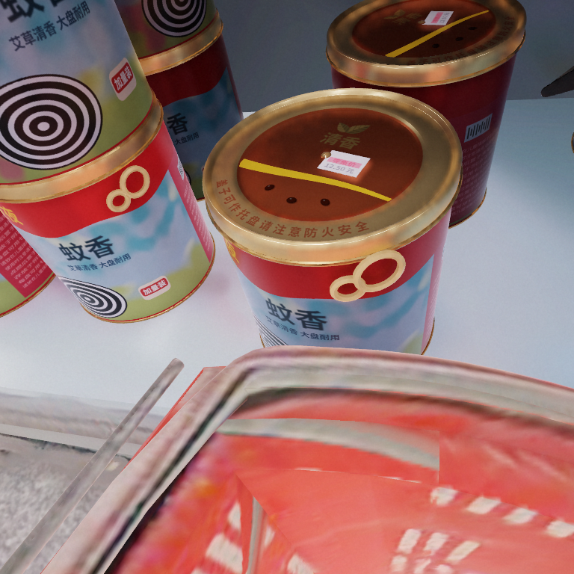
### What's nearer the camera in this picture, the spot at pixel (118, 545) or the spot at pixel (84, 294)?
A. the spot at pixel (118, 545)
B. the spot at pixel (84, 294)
A

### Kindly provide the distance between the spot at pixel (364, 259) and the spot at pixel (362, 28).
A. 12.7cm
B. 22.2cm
B

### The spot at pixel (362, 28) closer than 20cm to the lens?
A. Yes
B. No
B

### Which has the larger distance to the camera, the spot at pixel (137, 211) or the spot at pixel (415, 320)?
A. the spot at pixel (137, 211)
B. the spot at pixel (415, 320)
A

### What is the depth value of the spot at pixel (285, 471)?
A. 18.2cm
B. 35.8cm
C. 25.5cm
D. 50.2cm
A

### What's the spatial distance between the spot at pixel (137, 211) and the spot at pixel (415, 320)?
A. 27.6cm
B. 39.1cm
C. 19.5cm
C

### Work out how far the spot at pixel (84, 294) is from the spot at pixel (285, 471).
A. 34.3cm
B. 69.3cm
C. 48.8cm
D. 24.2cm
D

